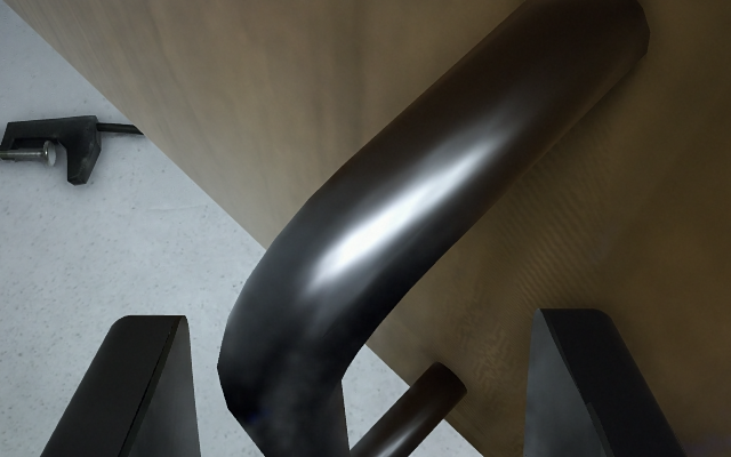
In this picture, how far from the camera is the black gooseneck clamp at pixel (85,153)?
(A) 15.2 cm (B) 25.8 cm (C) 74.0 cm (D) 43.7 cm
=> (C)
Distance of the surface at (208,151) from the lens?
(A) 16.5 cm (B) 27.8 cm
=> (A)
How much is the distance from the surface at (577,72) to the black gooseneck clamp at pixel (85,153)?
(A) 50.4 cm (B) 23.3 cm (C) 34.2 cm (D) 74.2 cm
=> (D)
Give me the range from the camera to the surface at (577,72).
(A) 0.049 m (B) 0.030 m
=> (A)
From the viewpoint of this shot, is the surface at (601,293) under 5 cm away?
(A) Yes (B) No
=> (B)
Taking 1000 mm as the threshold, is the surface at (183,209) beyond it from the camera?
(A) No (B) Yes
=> (A)
